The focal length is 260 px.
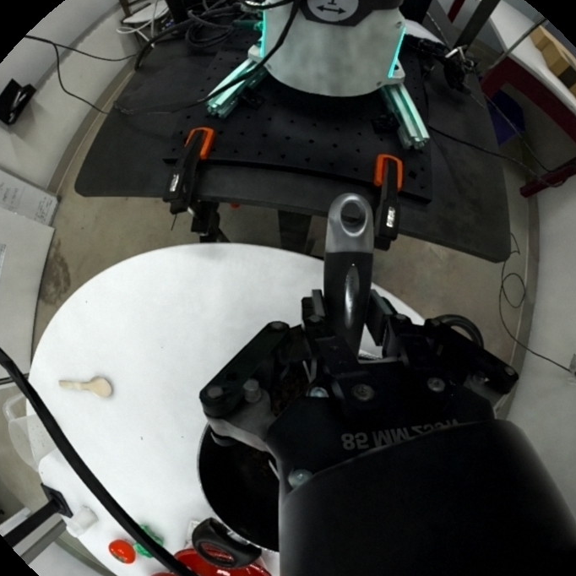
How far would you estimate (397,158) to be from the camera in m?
0.245

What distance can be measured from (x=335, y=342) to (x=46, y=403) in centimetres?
52.7

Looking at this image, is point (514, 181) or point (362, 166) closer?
point (362, 166)

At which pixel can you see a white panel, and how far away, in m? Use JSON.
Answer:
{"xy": [422, 41], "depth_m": 0.232}

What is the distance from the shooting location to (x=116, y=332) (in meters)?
0.301

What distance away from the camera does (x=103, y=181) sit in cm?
25.9

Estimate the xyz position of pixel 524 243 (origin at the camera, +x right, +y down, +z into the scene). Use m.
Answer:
(1.380, -0.280, 1.057)

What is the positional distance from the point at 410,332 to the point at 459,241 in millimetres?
205

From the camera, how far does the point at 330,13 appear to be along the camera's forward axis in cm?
12.2

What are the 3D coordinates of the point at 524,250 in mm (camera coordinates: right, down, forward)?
(1361, -237, 1053)

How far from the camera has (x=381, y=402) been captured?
0.217 ft

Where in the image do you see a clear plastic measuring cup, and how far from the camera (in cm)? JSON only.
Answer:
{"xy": [39, 441], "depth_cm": 22.0}

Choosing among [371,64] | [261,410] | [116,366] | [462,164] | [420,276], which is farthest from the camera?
[420,276]

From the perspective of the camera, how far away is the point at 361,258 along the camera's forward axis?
0.139 metres

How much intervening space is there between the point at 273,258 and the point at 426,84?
0.364 m

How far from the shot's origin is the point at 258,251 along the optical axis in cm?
30.9

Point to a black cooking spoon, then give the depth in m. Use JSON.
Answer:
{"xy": [348, 273], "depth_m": 0.140}

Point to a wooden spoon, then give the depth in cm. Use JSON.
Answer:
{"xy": [97, 388], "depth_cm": 29.0}

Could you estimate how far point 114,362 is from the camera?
29.7 cm

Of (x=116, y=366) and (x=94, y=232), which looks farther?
(x=94, y=232)

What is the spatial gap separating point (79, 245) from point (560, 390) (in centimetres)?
242.6
